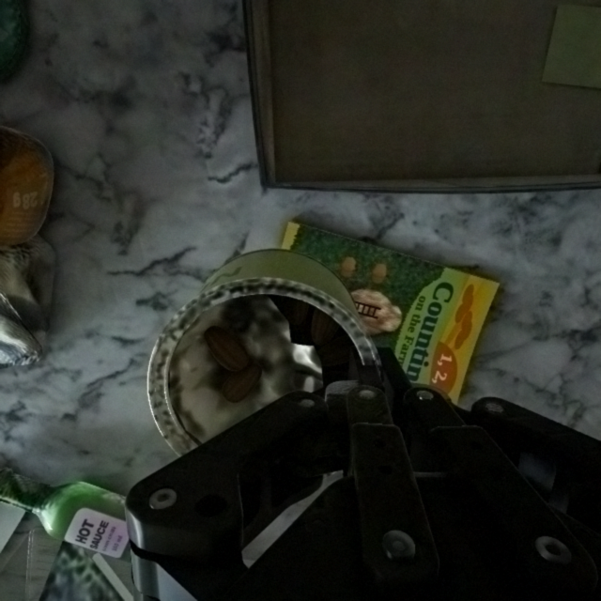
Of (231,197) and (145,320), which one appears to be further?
(145,320)

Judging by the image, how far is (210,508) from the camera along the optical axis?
81 mm

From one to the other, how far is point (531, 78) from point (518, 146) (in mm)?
48

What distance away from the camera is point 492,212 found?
0.346 meters

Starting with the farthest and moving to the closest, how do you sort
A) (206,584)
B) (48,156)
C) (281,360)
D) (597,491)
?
(48,156) > (281,360) > (597,491) > (206,584)

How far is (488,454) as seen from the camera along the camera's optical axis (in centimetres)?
9.0

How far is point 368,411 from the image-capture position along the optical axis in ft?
0.369

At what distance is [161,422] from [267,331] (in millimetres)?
51

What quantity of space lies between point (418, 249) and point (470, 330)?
0.286 ft

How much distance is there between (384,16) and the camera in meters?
0.301

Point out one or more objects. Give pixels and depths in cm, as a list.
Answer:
- almond (244,385): 16.7 cm

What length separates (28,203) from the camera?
11.60 inches

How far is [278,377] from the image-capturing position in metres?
0.168

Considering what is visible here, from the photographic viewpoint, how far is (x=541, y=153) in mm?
331

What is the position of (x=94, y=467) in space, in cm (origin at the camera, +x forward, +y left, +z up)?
(40.5, 20.1, -16.3)

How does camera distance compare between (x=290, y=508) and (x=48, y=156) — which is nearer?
(x=48, y=156)

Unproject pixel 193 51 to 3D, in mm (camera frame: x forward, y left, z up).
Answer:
(306, 79, 184)

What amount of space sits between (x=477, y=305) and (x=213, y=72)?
0.286 metres
